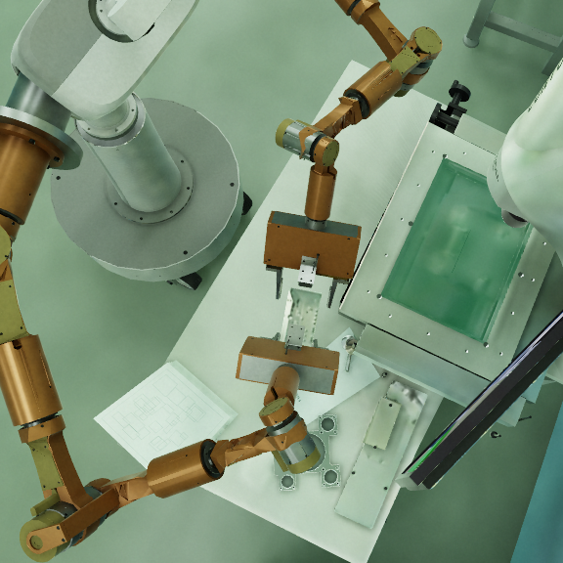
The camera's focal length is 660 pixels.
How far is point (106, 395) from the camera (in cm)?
210.8
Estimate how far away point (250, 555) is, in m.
2.04
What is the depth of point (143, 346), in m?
2.15
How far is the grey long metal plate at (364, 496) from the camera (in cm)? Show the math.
Real size ≈ 31.1 cm
Edges: (352, 519), (411, 388)
Size in the image = √((411 - 352)² + (519 - 388)²) = 144 px
Distance from the camera = focal length × real size / size in the image = 660 × 31.1 / 144 = 142.5 cm
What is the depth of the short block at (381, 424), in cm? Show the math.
Real size ≈ 10.7 cm
Edges: (373, 445), (391, 399)
Size in the image = √((391 - 373)² + (445 - 399)²) = 49 px
Distance from the camera = focal length × real size / size in the image = 660 × 10.7 / 49 = 144.1 cm
